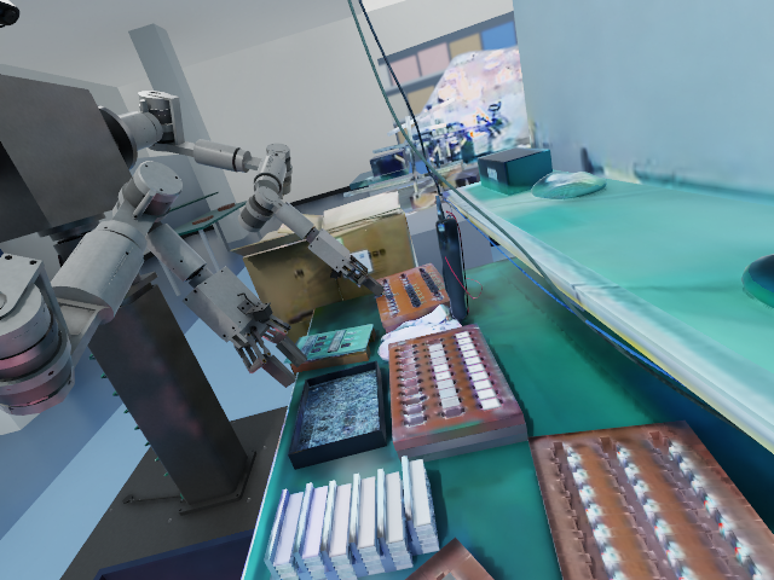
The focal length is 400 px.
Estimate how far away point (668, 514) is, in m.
0.399
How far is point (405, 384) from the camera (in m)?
0.693
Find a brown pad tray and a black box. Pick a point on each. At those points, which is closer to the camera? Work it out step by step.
Brown pad tray: pixel (411, 393), depth ~ 67.2 cm
Black box: pixel (502, 168), depth ~ 84.6 cm
Compare the depths: 67.2 < 84.6
Closer: brown pad tray
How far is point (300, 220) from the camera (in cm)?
94.2
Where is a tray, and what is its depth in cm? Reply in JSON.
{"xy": [518, 439], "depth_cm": 56.9}
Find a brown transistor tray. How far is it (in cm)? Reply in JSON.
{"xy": [396, 311], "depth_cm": 99.6}
